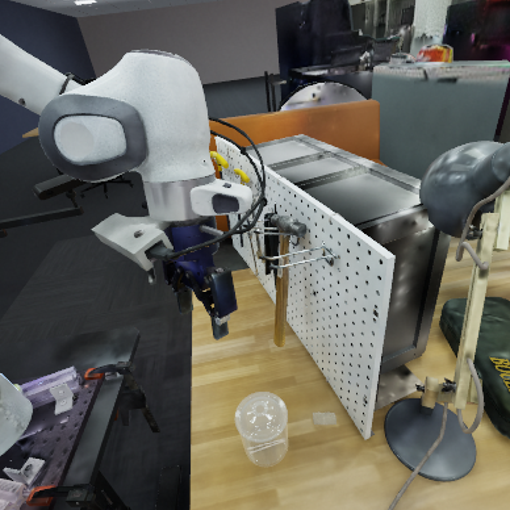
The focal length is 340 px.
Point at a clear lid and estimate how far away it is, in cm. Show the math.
Position in the image: (260, 419)
Edge pixels: (235, 417), (287, 417)
Apparent size = 287 - 235 = 52 px
True size: about 9.1 cm
Depth = focal length * true size / apparent size = 340 * 9.1 / 52 = 59.5 cm
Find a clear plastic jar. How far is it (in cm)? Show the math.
Position in the image: (258, 452)
Edge pixels: (245, 453), (287, 443)
Apparent size = sqrt((287 - 245)^2 + (453 - 443)^2) = 43 px
True size: about 7.5 cm
Depth = focal length * true size / apparent size = 340 * 7.5 / 43 = 59.3 cm
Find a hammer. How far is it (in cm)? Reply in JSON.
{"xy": [279, 333], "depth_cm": 75.1}
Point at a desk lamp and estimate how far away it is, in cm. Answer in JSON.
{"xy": [450, 187], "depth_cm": 48.8}
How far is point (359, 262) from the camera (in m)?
0.482
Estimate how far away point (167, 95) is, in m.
0.345
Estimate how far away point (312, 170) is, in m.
0.776
